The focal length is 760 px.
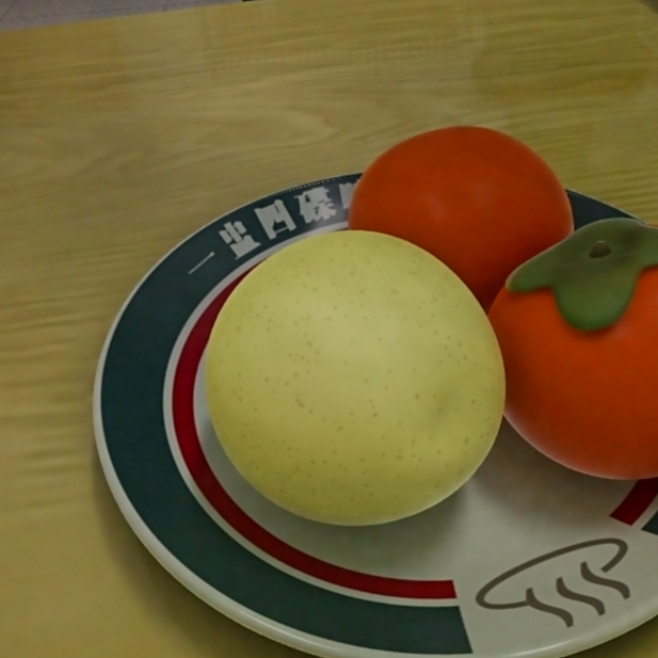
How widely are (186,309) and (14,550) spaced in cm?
9.3

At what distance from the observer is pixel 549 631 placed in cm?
16.8

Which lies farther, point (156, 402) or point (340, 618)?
point (156, 402)

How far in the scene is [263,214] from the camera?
295 millimetres

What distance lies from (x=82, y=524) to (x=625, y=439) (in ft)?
0.494

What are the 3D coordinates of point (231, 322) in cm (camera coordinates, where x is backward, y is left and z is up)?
(-17.9, 2.3, 0.2)

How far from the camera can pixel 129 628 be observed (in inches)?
7.81

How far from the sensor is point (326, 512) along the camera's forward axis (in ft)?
0.586

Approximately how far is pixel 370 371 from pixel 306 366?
0.014 m

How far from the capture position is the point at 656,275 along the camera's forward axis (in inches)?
7.08

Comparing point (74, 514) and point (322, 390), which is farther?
point (74, 514)

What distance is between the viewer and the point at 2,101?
0.441 meters

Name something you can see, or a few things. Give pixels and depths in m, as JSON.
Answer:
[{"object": "yellow pear", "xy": [326, 389], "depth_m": 0.161}]

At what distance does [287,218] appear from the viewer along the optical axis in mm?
297

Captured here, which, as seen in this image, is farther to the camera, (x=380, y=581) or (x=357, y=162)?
(x=357, y=162)

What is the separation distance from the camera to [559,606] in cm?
17.7

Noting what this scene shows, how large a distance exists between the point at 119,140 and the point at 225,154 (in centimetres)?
6.2

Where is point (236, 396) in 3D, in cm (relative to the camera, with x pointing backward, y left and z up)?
(-17.3, 2.1, -1.5)
